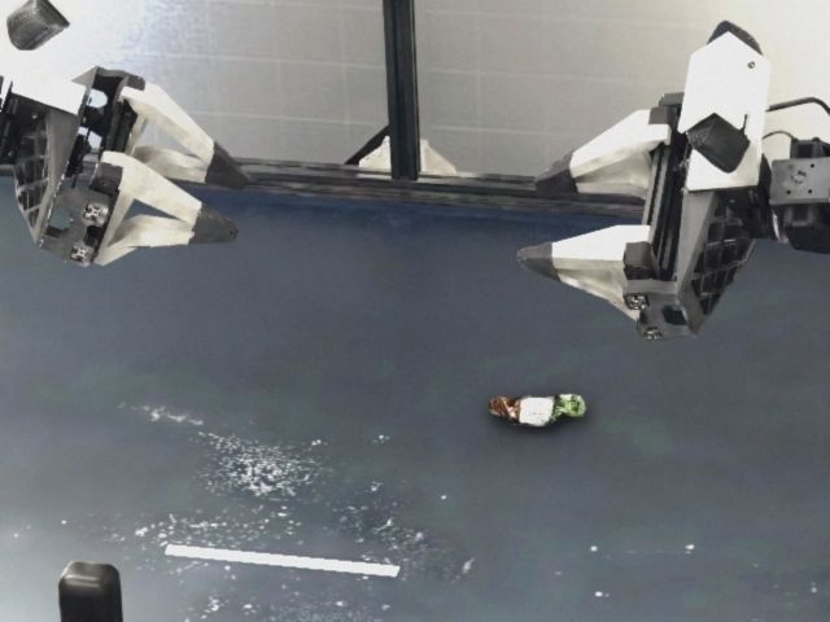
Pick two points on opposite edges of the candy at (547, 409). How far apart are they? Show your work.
Real span ≈ 6.3 cm
Edge pixels: (491, 412), (585, 408)
Apparent span = √((585 - 491)² + (412 - 408)²) = 94 px
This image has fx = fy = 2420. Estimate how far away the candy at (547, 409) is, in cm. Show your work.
Depth = focal length × real span / apparent span = 2420 × 6.3 / 94 = 162.2 cm
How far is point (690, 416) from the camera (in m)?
1.606
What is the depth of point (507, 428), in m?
1.604
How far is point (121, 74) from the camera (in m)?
1.483
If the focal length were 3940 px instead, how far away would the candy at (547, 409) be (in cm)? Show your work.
Depth = focal length × real span / apparent span = 3940 × 6.3 / 94 = 264.1 cm
